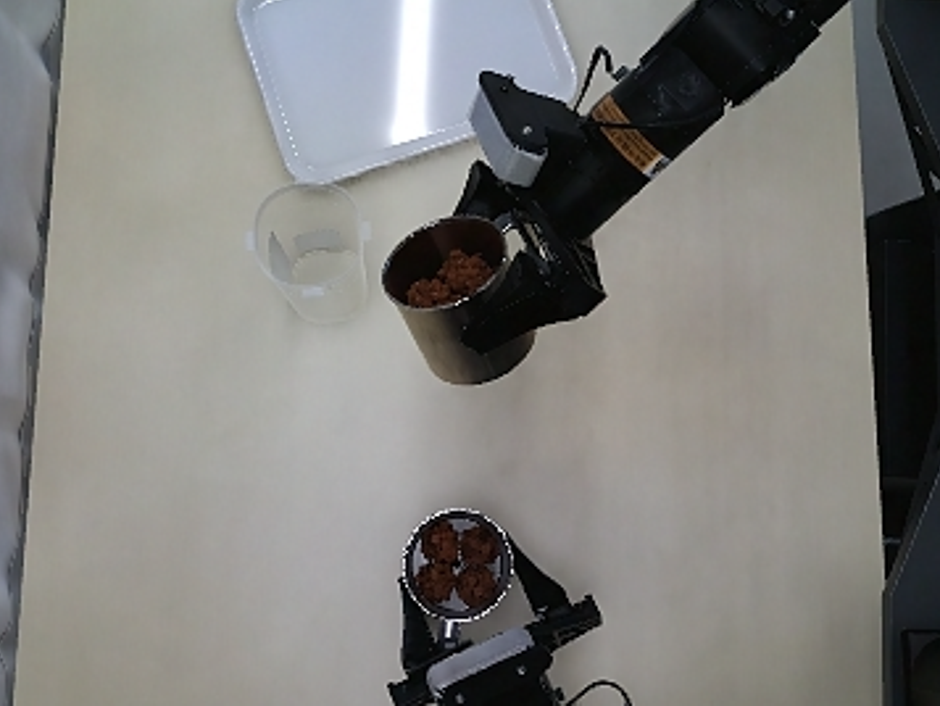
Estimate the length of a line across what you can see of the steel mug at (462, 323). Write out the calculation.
Actual size ≈ 11.0 cm
Opposite edges: (439, 218), (476, 384)
Size in pixels = √((476 - 439)² + (384 - 218)²) = 170 px
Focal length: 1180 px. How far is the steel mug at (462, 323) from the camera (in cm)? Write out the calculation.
Distance from the camera = focal length · actual size / size in pixels = 1180 · 11.0 / 170 = 76.4 cm
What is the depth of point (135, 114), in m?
1.02
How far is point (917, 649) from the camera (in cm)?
90.7
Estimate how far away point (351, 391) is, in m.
0.98
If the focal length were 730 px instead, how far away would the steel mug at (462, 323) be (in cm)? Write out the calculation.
Distance from the camera = focal length · actual size / size in pixels = 730 · 11.0 / 170 = 47.2 cm
